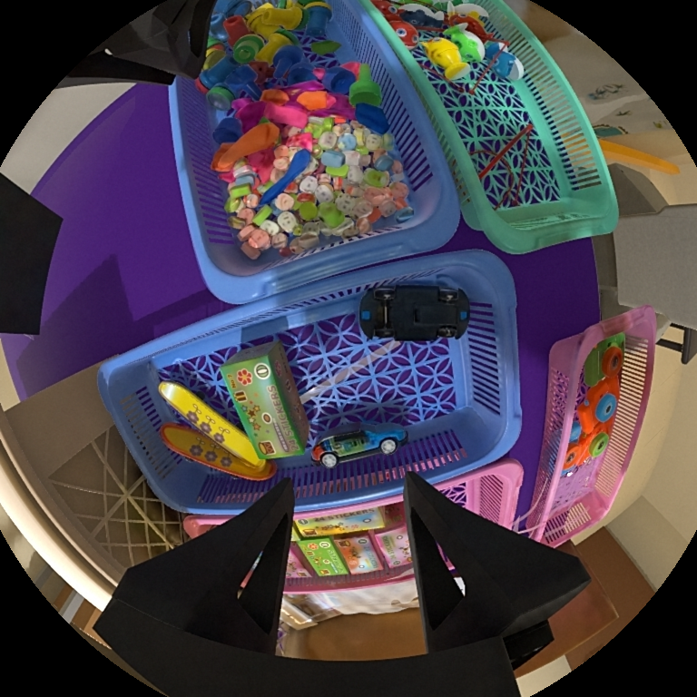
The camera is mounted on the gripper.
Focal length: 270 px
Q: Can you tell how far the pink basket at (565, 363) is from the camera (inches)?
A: 5.9 in.
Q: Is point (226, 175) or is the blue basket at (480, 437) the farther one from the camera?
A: The blue basket at (480, 437).
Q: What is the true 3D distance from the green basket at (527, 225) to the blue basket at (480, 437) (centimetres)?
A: 14.0 cm.
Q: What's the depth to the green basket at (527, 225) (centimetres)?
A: 12.4 cm.
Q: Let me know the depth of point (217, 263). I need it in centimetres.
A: 12.2 cm.
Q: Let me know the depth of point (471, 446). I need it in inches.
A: 6.4 in.
